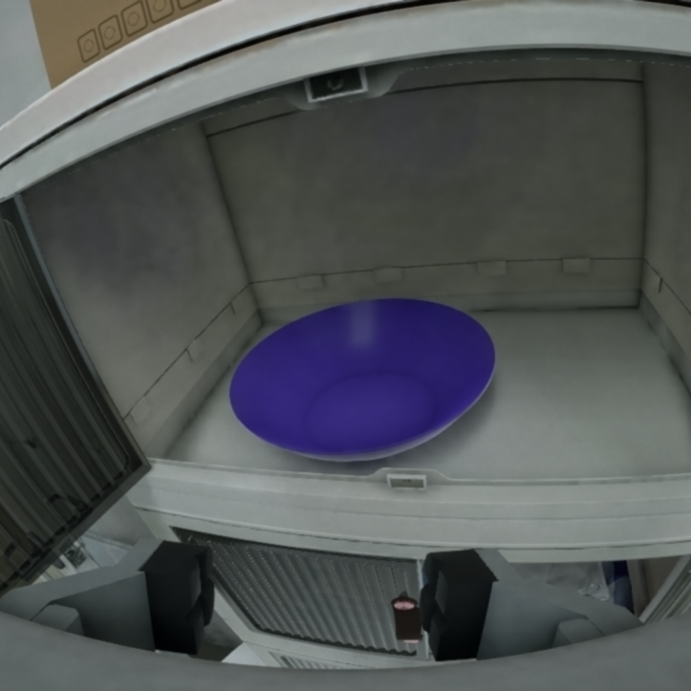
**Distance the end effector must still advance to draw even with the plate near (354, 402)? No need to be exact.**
28 centimetres along the approach axis.

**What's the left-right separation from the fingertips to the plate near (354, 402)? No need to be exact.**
Best guess: 3 centimetres to the right.

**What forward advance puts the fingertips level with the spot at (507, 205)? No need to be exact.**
Something like 30 centimetres.

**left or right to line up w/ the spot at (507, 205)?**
Right.

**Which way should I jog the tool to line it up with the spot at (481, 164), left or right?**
Looks like right.

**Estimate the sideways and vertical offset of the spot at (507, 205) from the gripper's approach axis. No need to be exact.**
It's 18 centimetres to the right and 19 centimetres up.

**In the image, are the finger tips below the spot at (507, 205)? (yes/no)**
Yes.

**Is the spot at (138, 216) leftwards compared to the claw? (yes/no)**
Yes.

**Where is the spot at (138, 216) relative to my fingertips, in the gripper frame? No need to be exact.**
The hand-frame displacement from the fingertips to the spot at (138, 216) is 15 centimetres to the left, 16 centimetres up and 26 centimetres forward.

